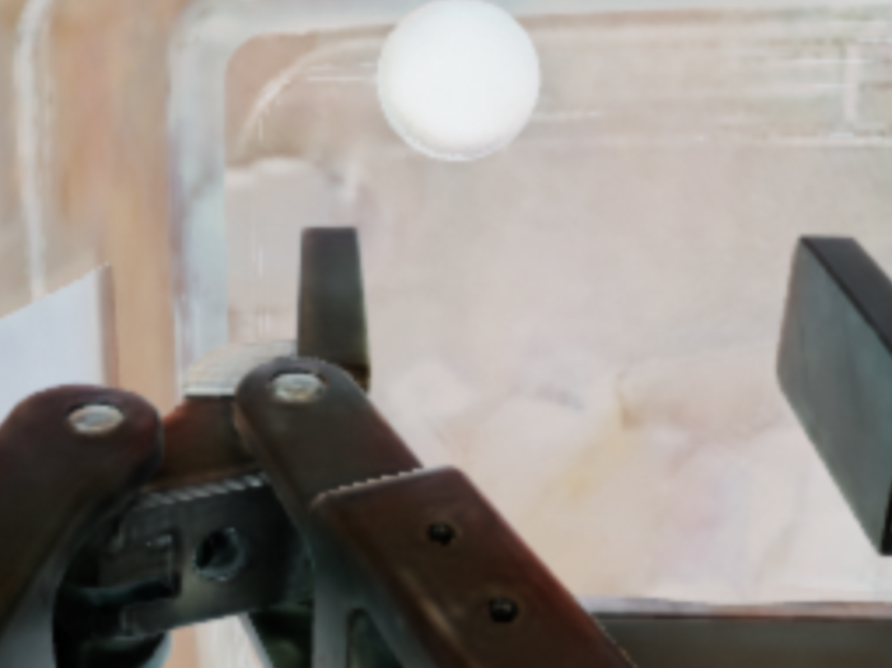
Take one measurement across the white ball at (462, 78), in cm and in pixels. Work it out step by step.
Actual span ≈ 3.4 cm
Edge pixels: (378, 78), (538, 78)
Span in the image = 538 - 378 = 160 px
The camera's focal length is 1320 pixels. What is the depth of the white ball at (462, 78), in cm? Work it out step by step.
Depth = focal length * actual span / span in the image = 1320 * 3.4 / 160 = 28.1 cm
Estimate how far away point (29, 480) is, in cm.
10.8
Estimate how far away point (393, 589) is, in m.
0.09
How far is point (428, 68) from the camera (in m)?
0.28
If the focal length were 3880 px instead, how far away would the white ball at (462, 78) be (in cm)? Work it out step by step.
Depth = focal length * actual span / span in the image = 3880 * 3.4 / 160 = 82.5 cm
